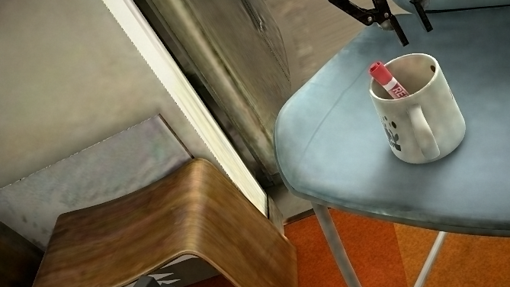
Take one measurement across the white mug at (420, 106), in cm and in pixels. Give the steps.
True size ≈ 9.0 cm
Opposite edges: (382, 124), (451, 93)
Apparent size = √((451 − 382)² + (124 − 93)²) = 76 px
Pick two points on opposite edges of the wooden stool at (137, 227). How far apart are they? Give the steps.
True size ≈ 52.7 cm
Opposite edges: (54, 227), (275, 227)
Apparent size = 275 − 54 = 221 px
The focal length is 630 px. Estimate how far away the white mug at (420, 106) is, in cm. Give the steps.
Depth = focal length × true size ÷ apparent size = 630 × 9.0 ÷ 76 = 74.6 cm
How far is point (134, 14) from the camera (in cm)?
134.3
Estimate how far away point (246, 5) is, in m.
1.983
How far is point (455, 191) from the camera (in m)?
0.716
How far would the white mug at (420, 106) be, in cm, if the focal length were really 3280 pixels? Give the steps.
Depth = focal length × true size ÷ apparent size = 3280 × 9.0 ÷ 76 = 388.4 cm
